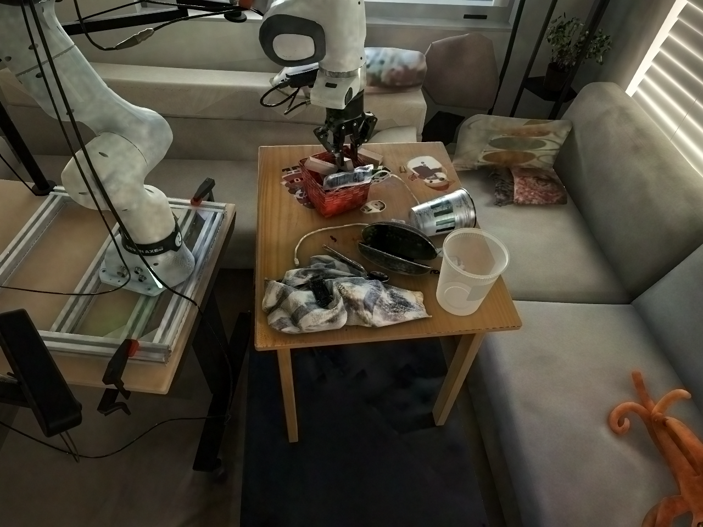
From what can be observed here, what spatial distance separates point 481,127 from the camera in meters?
1.99

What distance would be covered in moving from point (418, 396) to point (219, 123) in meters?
1.52

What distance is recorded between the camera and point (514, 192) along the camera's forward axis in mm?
1887

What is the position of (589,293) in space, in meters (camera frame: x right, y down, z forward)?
(0.852, 0.107, 1.584)

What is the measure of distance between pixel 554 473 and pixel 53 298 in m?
1.36

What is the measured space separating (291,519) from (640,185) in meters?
1.58

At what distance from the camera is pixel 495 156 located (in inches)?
74.75

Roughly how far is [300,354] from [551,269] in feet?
3.18

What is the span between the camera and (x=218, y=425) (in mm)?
1497

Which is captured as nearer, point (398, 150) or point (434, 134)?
point (398, 150)

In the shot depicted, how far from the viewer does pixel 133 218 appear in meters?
0.92

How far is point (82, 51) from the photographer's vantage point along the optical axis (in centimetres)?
219.2

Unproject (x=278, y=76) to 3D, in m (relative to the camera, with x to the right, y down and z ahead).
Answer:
(-0.326, -0.838, 1.983)

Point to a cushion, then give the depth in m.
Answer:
[529, 142], 1.908 m

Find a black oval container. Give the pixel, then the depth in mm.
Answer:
[400,253], 933 mm

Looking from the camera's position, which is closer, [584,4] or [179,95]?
[179,95]

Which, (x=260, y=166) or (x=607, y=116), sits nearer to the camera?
(x=260, y=166)

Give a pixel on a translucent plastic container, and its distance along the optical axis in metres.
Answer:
(468, 260), 0.862 metres

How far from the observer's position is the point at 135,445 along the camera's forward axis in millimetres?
1546

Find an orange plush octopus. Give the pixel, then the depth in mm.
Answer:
[690, 458], 1125 mm

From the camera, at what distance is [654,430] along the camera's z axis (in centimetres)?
113.9
